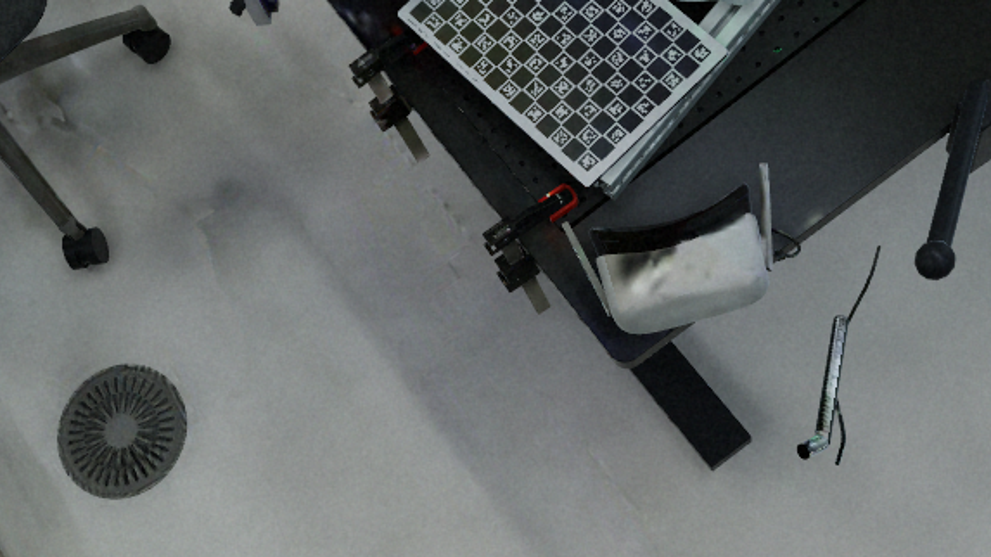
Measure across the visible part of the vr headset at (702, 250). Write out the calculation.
Real size ≈ 18.1 cm
Edge pixels: (591, 284), (771, 230)
Apparent size = √((771 − 591)² + (284 − 230)²) = 188 px
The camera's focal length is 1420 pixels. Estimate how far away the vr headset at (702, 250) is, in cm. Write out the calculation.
Distance from the camera = focal length × real size / apparent size = 1420 × 18.1 / 188 = 136.7 cm
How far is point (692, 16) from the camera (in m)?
1.506
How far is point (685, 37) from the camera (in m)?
1.451
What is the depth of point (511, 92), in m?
1.477
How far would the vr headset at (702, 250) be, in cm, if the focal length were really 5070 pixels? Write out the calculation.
Distance from the camera = focal length × real size / apparent size = 5070 × 18.1 / 188 = 488.1 cm
